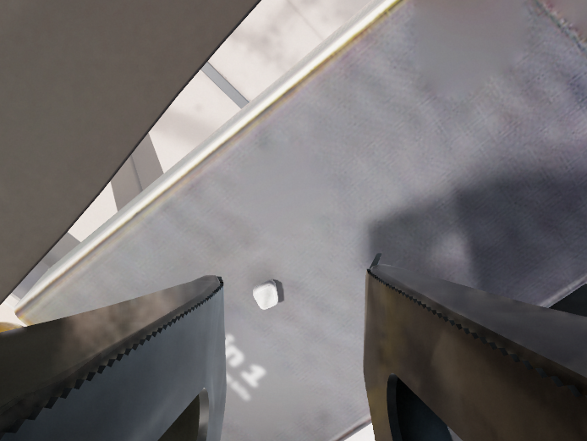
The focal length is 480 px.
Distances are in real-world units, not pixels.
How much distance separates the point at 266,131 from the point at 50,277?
6.9 centimetres

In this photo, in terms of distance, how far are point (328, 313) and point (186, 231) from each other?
1.75 inches

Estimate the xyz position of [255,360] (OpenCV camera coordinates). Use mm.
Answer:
(-11, 39, 135)

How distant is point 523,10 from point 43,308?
0.454 ft

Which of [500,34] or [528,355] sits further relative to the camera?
[500,34]

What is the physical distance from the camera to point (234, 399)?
5.49 inches

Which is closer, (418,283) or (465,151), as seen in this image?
(418,283)

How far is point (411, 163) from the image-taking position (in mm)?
117

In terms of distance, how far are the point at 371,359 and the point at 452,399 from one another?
0.030 m

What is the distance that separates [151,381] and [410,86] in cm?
9.5

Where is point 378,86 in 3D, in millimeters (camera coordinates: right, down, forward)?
(20, -31, 110)

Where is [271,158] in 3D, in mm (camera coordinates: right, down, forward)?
(-5, -15, 115)

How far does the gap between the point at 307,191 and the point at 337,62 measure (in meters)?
0.031

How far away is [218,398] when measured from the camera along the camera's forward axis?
0.207ft

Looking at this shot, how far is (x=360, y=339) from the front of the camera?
13.4 centimetres

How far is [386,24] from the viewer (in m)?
0.106

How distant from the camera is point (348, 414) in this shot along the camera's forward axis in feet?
0.470

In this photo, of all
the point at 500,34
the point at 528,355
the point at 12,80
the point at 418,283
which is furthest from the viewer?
the point at 12,80

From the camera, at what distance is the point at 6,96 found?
0.432ft

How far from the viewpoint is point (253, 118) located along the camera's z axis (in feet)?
0.367

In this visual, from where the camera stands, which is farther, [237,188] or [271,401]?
[271,401]

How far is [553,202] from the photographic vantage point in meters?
0.123

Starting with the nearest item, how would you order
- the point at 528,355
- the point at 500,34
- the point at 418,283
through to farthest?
the point at 528,355, the point at 418,283, the point at 500,34
